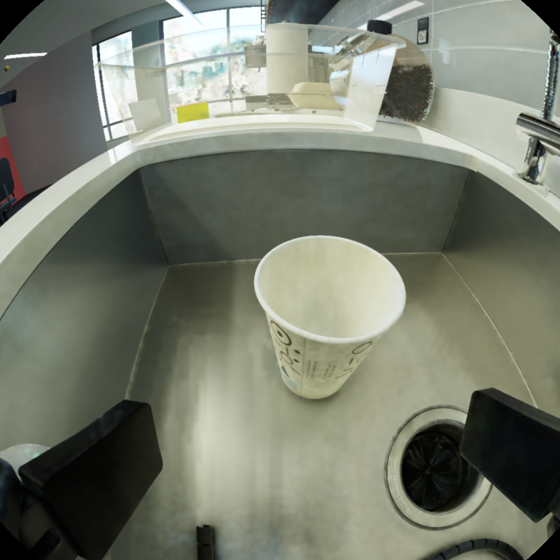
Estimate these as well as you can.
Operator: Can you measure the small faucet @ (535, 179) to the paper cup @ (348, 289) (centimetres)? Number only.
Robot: 26.7
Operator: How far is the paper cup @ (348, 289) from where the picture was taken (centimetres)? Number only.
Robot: 19.0
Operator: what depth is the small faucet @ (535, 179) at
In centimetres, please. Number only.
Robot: 16.6
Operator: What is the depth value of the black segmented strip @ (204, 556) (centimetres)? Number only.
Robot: 9.1
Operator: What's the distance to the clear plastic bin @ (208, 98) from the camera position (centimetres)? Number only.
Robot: 20.9
